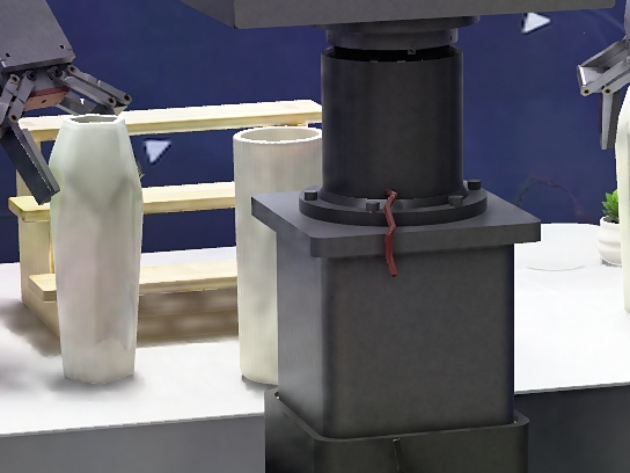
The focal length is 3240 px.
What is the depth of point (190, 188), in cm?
290.5
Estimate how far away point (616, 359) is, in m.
2.720
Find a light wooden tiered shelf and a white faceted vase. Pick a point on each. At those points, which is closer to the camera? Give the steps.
Light wooden tiered shelf: pixel (212, 122), depth: about 292.1 cm
White faceted vase: pixel (97, 155), depth: about 263.0 cm
Comparison: 263.0 < 292.1
Closer: white faceted vase
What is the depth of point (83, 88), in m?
2.709
